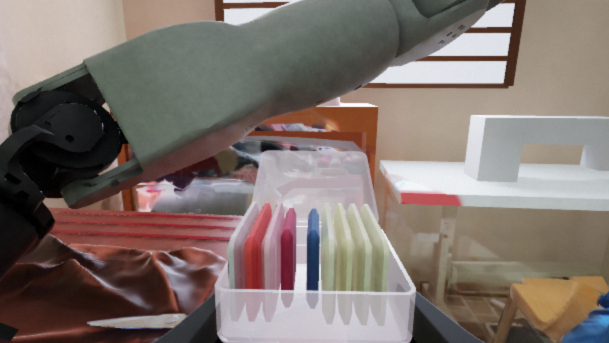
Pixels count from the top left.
estimated depth of the black handled scissors at x=143, y=322 (metres) = 0.376
extra depth of the point at x=420, y=1 over the point at x=141, y=46 (metres) = 0.131
the point at x=503, y=314 depth value (metres) = 1.272
the point at x=403, y=46 range from camera (metres) = 0.360
closer to viewer the point at x=13, y=313 vs the point at x=190, y=65 = point at x=190, y=65
viewer distance to the point at x=72, y=292 (metres) = 0.435
